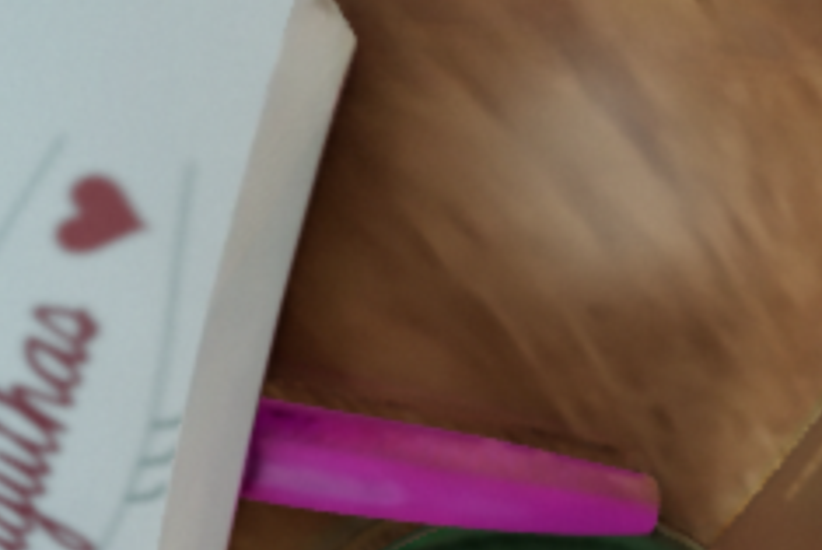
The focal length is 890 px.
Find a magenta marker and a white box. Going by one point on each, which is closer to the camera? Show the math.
Magenta marker: at (407, 474), depth ~ 12.2 cm
White box: at (120, 71), depth ~ 8.3 cm
Depths: 8.3 < 12.2
Closer to the camera: white box
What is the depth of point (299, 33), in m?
0.088
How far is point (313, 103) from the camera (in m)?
0.100
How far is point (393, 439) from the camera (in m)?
0.124
